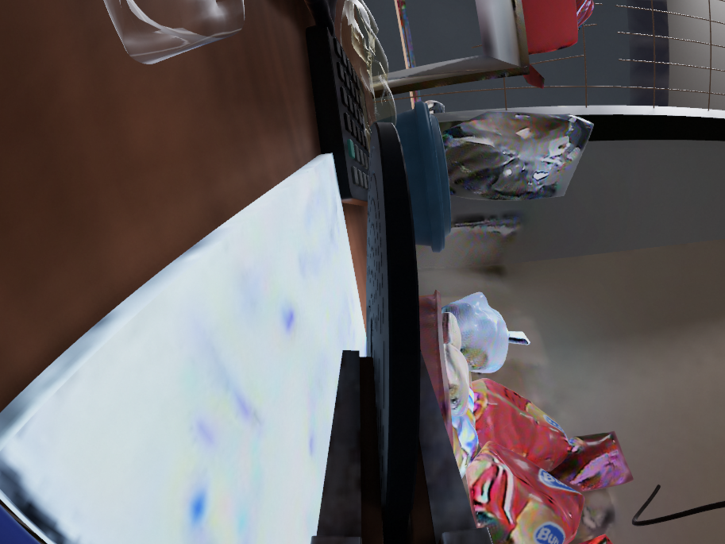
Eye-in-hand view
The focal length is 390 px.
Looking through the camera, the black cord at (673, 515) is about 217 millimeters away.
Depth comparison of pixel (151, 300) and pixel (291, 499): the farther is pixel (291, 499).
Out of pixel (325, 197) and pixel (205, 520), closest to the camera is pixel (205, 520).
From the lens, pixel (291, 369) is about 120 millimeters away.
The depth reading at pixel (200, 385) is 71 millimeters.
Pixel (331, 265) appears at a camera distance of 184 millimeters.
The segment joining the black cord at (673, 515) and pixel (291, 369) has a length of 368 millimeters.
